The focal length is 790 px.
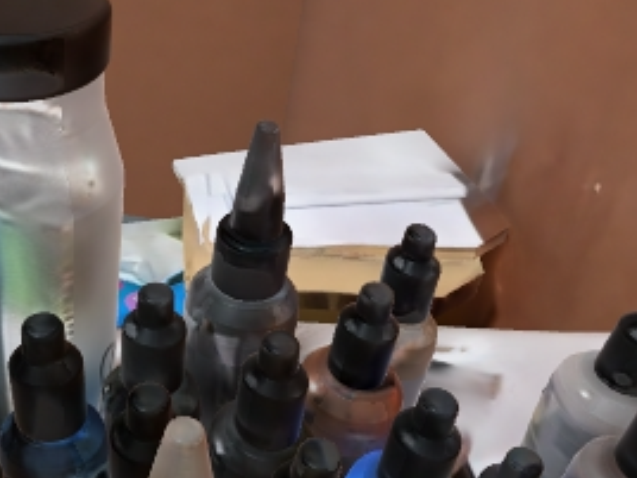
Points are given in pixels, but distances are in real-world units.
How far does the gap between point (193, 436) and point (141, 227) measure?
660 mm

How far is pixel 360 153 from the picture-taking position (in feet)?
2.455

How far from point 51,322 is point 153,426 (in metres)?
0.033

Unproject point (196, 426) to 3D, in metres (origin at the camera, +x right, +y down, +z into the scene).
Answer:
(-0.019, 0.029, 0.121)

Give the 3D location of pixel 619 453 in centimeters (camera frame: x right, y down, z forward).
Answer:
(8.0, 5.7, 21.6)

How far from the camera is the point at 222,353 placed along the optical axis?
220mm

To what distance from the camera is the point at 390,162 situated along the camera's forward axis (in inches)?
29.10

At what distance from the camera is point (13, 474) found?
184 mm

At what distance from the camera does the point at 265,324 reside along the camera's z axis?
21.7 cm

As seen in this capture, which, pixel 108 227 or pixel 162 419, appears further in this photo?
pixel 108 227

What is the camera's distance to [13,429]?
0.606 feet

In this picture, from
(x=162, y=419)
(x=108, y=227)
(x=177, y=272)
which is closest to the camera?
(x=162, y=419)

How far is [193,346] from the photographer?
225 millimetres

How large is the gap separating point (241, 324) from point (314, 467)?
6.6cm

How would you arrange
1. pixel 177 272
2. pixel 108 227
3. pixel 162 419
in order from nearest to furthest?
pixel 162 419 < pixel 108 227 < pixel 177 272

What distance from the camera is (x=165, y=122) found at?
152.2 cm

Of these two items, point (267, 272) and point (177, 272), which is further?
point (177, 272)

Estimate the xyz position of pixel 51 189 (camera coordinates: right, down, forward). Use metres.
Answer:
(-0.063, -0.012, 0.181)

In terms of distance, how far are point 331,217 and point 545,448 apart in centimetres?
40.5

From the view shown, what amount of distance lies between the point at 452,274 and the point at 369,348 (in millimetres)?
438

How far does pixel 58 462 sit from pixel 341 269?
44.9 cm

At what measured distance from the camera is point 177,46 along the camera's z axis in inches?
56.51
